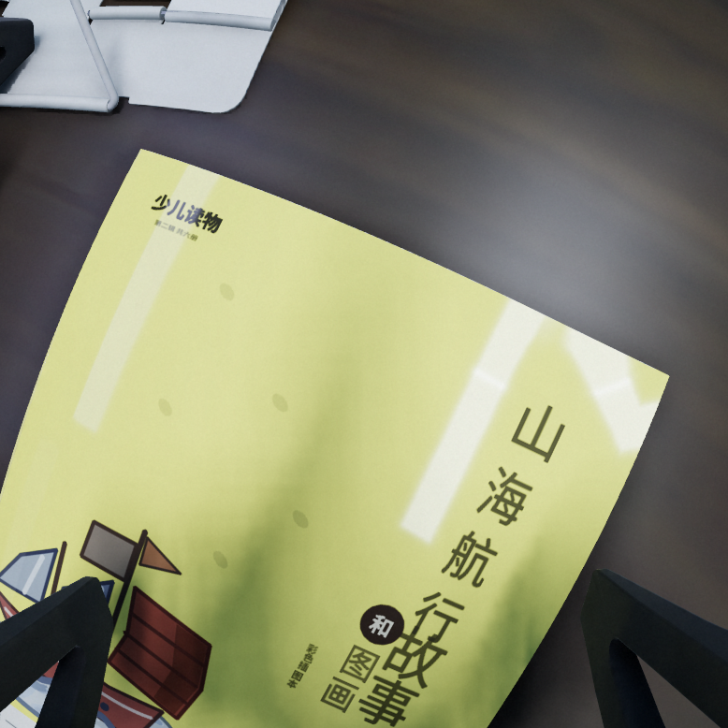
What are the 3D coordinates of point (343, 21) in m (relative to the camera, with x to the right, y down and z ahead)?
(-0.006, -0.115, 0.167)

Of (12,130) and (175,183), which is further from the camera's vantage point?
(12,130)

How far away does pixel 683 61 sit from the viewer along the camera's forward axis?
6.19 inches

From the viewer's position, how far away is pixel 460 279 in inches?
5.76

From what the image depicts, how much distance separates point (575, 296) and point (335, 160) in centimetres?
8.0

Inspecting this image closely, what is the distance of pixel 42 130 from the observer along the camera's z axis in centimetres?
17.3

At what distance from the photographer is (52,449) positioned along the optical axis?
15.2cm

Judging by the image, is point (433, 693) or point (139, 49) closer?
point (433, 693)

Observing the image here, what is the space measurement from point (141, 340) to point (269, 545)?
0.07 meters

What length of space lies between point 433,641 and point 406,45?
0.588ft

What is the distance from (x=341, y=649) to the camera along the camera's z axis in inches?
5.56

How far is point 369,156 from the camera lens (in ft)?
0.53

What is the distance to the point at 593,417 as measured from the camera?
0.461 feet

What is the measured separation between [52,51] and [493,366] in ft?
0.65

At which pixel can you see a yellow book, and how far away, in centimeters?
(386, 488), 14.4 centimeters

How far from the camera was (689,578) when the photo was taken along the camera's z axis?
0.475ft

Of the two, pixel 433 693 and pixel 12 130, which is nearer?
pixel 433 693

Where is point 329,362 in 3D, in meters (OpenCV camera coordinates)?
(-0.009, 0.000, 0.147)
